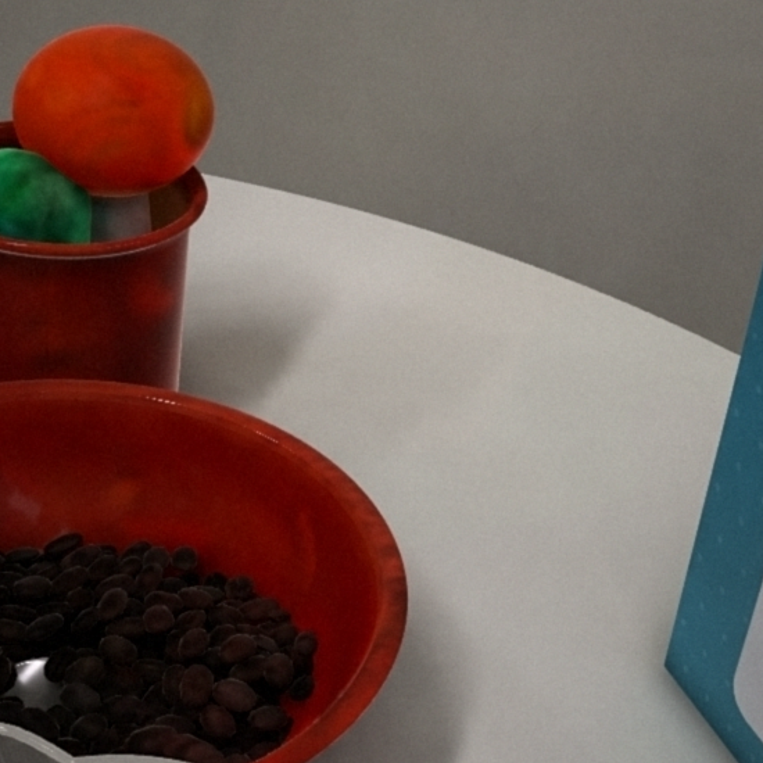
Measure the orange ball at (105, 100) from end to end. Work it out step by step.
Physical size ≈ 5.6 cm
Opposite edges: (36, 54), (196, 162)
Size in pixels = √((196 - 36)² + (162 - 54)²) = 193 px
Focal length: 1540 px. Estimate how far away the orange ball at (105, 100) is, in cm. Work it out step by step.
Depth = focal length × physical size / size in pixels = 1540 × 5.6 / 193 = 44.7 cm
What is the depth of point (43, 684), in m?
0.389
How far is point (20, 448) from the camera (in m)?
0.423
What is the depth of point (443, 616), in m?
0.457
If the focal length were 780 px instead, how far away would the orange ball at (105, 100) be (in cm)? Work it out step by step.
Depth = focal length × physical size / size in pixels = 780 × 5.6 / 193 = 22.6 cm
